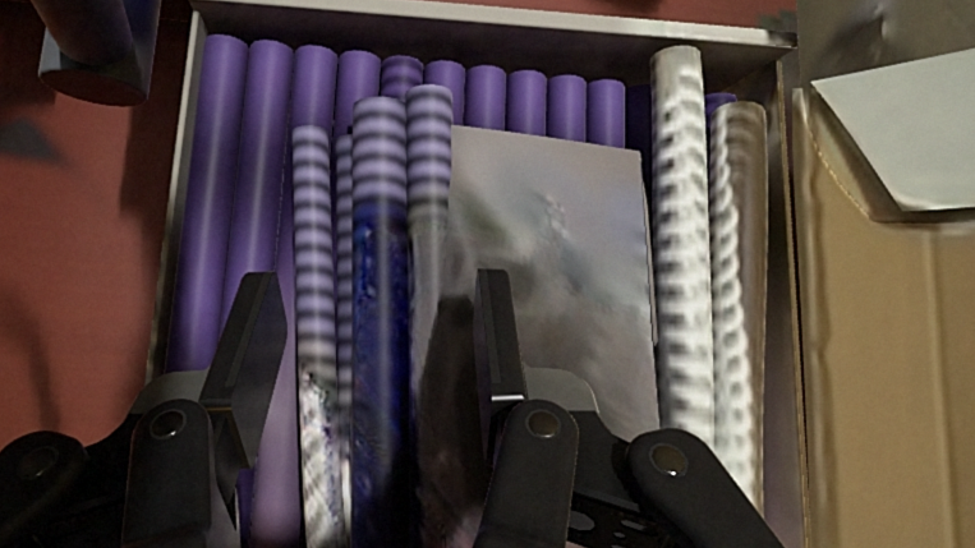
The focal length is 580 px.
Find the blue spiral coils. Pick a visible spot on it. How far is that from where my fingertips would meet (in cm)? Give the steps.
Where the fingertips would meet: pixel (378, 291), depth: about 13.9 cm
Blue spiral coils: pixel (385, 543), depth: about 14.7 cm
Ahead = object depth - fingertip depth = 14.7 - 13.9 = 0.8 cm
Right of the fingertips: about 0.1 cm
Down from the fingertips: about 6.5 cm
Total distance = sqrt(ahead^2 + right^2 + down^2) = sqrt(0.8^2 + 0.1^2 + 6.5^2) = 6.5 cm
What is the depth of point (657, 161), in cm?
18.3
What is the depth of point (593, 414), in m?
0.101
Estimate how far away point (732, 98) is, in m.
0.208
